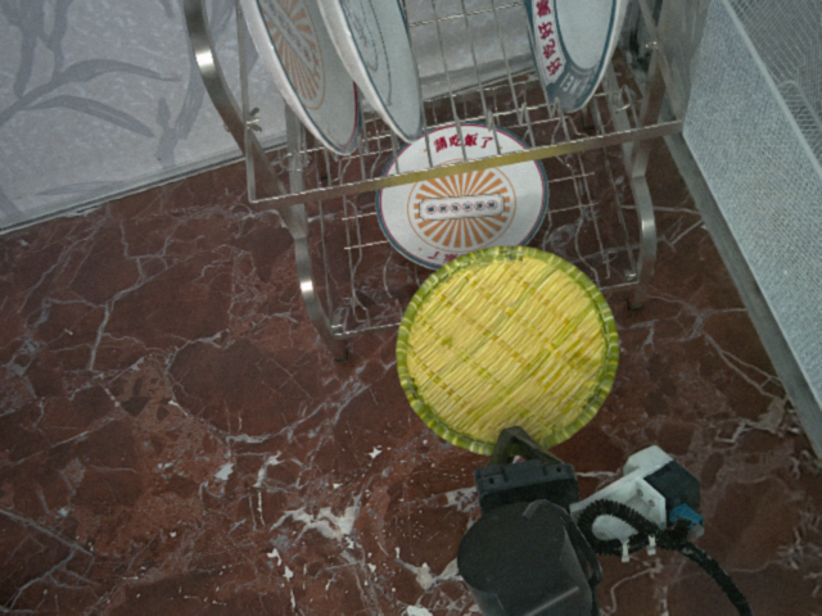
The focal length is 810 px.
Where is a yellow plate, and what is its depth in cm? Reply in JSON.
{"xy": [556, 349], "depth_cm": 66.3}
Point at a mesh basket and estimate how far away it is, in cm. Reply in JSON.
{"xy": [728, 216], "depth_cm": 64.8}
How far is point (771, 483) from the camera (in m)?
0.755
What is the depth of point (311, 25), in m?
0.635
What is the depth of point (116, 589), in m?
0.797
